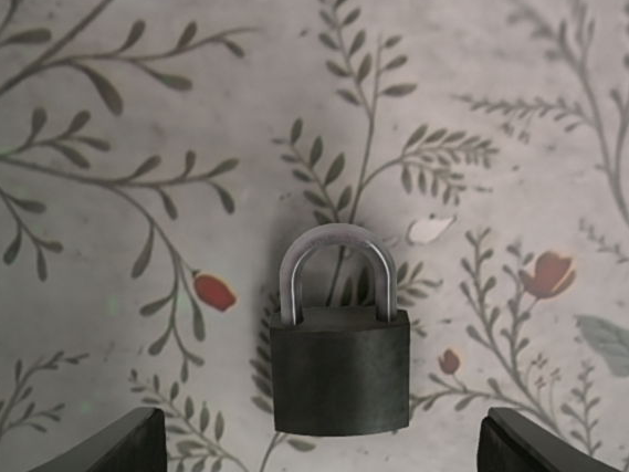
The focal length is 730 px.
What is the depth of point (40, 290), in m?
0.174
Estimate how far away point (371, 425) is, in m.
0.171
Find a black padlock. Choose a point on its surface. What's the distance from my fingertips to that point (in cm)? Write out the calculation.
Where the fingertips would meet: at (323, 444), depth ≈ 14.2 cm
Black padlock: at (320, 357), depth ≈ 16.5 cm
Ahead = object depth - fingertip depth = 16.5 - 14.2 = 2.3 cm
Right of the fingertips ≈ -0.1 cm
Down from the fingertips ≈ -1.2 cm
Total distance = √(ahead² + right² + down²) = √(2.3² + (-0.1)² + (-1.2)²) = 2.6 cm
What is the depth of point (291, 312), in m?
0.165
